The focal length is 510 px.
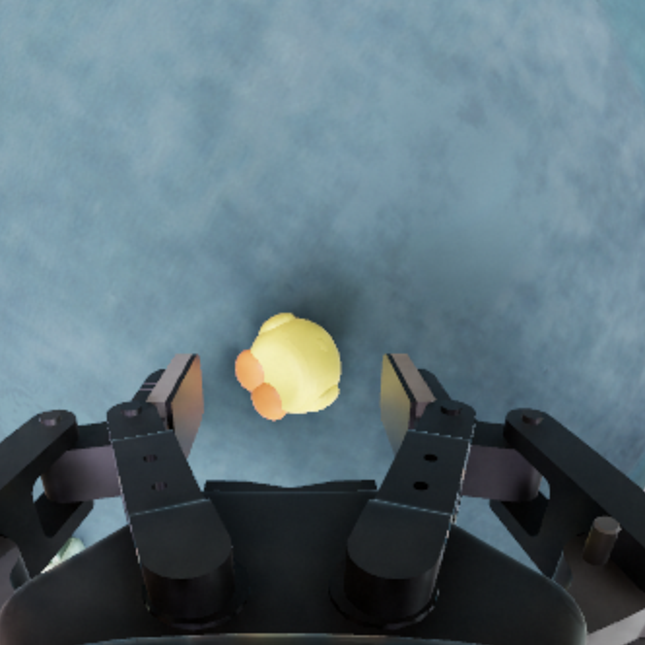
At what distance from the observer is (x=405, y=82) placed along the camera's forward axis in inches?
6.32

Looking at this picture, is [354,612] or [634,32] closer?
[354,612]

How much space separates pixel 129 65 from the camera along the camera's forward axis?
0.15 meters

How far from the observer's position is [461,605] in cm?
5.9

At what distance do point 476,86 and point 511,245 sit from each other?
0.195 feet

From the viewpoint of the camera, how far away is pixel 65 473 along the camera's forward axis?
101mm

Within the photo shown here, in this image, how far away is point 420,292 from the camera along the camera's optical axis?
0.18 metres

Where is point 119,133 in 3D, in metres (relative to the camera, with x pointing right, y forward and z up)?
(-0.070, 0.160, 0.067)

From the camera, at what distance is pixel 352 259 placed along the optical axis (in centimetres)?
17.8

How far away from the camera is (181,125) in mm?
161

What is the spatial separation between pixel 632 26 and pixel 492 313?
134 millimetres

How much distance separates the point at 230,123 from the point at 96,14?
66 mm

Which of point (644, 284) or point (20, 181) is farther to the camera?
point (644, 284)

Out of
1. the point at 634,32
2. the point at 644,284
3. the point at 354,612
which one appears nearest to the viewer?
the point at 354,612

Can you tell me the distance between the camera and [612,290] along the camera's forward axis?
7.36 inches

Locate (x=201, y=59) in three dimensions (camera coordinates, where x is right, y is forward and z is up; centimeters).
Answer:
(-4.0, 15.4, 9.0)

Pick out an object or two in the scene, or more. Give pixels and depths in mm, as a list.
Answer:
- yellow toy duck (292, 379): 160 mm

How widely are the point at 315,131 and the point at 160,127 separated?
0.05 m
